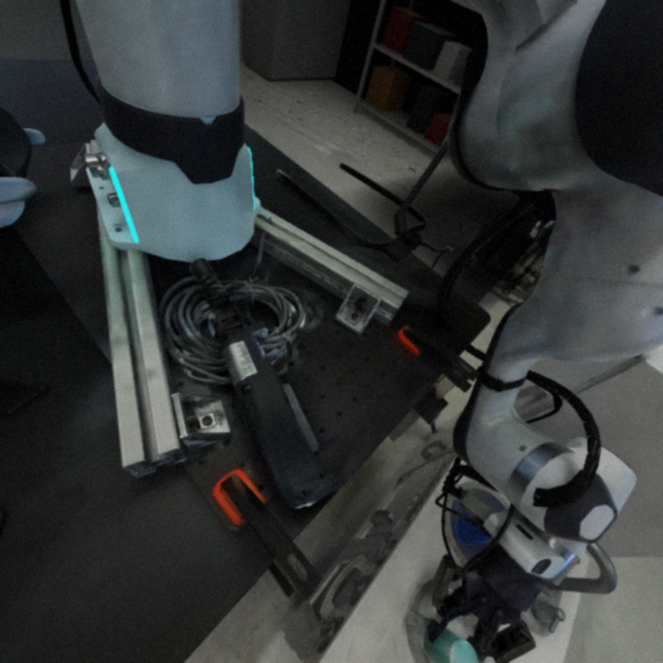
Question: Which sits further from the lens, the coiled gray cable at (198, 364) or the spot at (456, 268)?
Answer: I'd go with the spot at (456, 268).

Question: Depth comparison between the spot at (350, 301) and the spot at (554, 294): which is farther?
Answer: It would be the spot at (350, 301).

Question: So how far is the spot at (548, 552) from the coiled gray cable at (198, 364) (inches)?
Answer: They're about 18.4 inches apart.

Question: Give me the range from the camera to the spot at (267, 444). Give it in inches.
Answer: It's 10.3 inches away.

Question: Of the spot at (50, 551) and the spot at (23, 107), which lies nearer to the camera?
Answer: the spot at (50, 551)

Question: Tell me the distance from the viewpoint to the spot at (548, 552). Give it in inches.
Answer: The depth is 14.7 inches.

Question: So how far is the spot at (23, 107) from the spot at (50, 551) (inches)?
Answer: About 27.8 inches.

